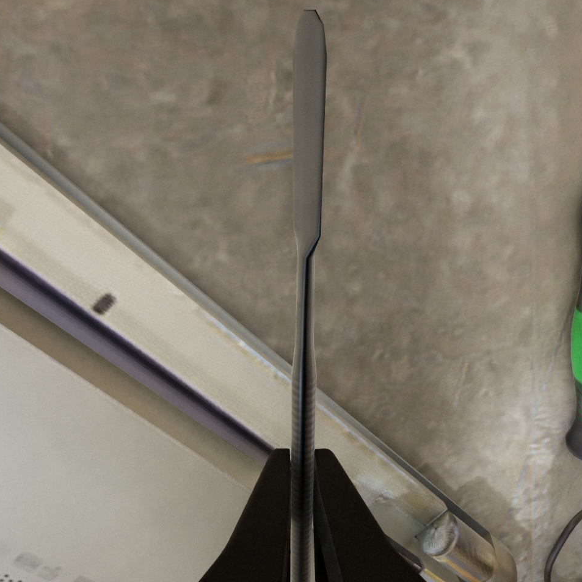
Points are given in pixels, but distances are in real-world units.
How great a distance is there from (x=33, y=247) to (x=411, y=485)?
0.137 m

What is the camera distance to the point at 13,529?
144 mm

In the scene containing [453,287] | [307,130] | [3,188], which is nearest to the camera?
[307,130]

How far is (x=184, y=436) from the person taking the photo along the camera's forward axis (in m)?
0.148

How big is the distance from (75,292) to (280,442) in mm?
73

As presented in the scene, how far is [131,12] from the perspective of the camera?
116 millimetres

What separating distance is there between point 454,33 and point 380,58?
0.060 ft

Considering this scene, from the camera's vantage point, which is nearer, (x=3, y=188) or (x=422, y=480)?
(x=3, y=188)

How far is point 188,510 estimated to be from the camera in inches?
6.08

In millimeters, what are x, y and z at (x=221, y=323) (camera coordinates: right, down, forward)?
(-18, 8, 146)

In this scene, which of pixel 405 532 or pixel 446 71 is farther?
pixel 405 532

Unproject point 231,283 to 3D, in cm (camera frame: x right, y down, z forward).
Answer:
(-1.6, -0.2, 14.7)

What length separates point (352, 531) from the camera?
75 mm

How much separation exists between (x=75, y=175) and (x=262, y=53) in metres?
0.050

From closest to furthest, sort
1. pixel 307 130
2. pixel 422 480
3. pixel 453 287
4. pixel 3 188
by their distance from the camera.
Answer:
pixel 307 130
pixel 3 188
pixel 453 287
pixel 422 480

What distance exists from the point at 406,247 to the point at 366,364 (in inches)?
1.52

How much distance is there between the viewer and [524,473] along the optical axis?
0.201 meters

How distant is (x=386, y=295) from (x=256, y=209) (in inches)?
1.78

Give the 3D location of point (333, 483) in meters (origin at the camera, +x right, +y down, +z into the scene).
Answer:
(0.007, 0.031, 0.089)

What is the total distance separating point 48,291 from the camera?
13.2cm

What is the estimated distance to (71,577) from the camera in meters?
0.155

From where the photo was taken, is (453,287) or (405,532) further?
(405,532)

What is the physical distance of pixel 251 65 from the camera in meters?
0.125
